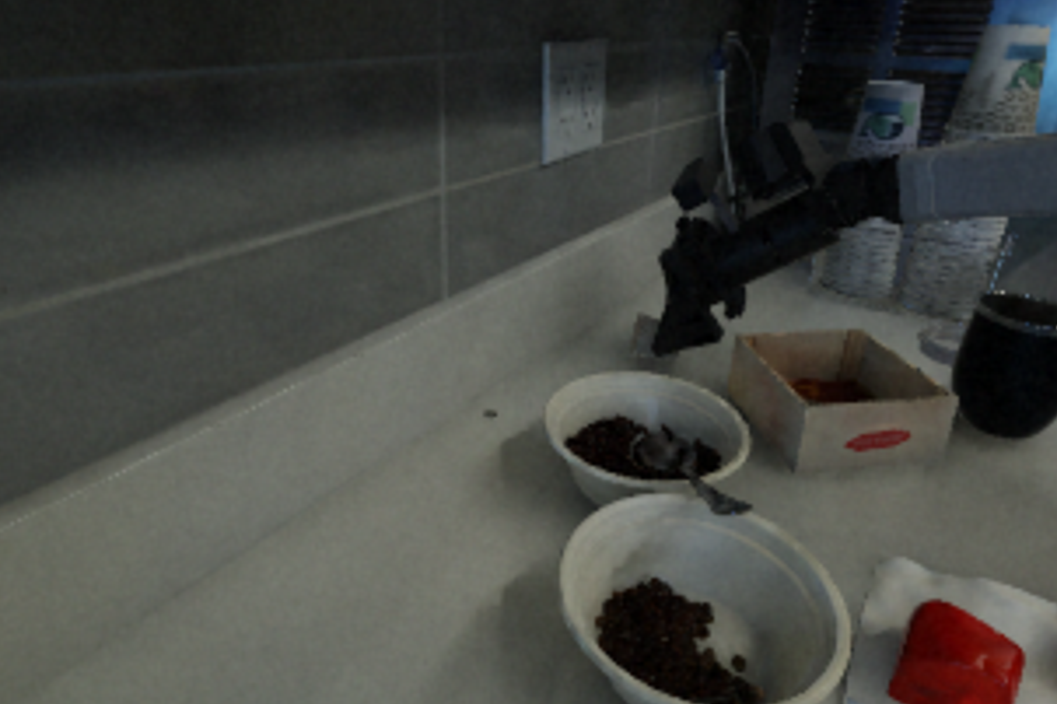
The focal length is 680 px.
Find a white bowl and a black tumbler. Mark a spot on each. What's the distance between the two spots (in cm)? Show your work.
White bowl: at (666, 537), depth ~ 43.4 cm
Black tumbler: at (1034, 344), depth ~ 55.4 cm
Difference in the image plane ~ 34.6 cm
Depth difference = 55.4 - 43.4 = 12.0 cm
Total distance = sqrt(difference in the image plane**2 + depth difference**2) = sqrt(34.6**2 + 12.0**2) = 36.6 cm
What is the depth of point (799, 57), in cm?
93.4
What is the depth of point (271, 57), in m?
0.415
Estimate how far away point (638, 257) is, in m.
0.878
